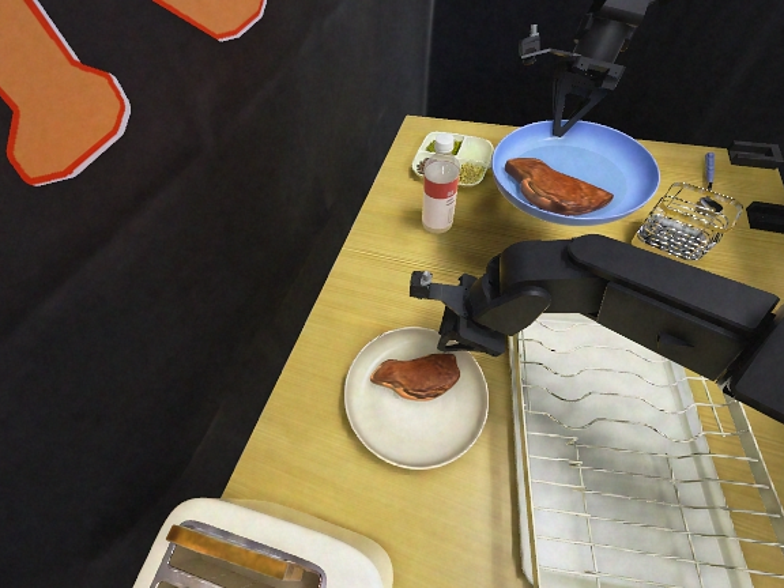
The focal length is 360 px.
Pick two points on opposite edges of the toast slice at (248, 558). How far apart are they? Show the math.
Actual size ≈ 13.3 cm
Edges: (168, 531), (302, 577)
Apparent size = √((302 − 168)² + (577 − 531)²) = 142 px
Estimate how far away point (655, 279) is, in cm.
30.7
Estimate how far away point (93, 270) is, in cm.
35.9
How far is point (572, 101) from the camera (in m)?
1.389
